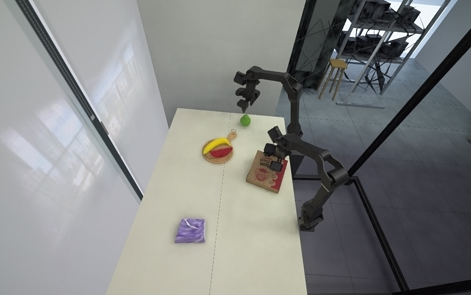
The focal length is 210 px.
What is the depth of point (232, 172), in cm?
116.8
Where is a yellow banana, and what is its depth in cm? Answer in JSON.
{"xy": [218, 140], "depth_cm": 125.3}
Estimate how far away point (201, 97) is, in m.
1.76
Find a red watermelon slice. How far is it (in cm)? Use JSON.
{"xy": [216, 153], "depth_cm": 118.3}
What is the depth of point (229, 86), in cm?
166.5
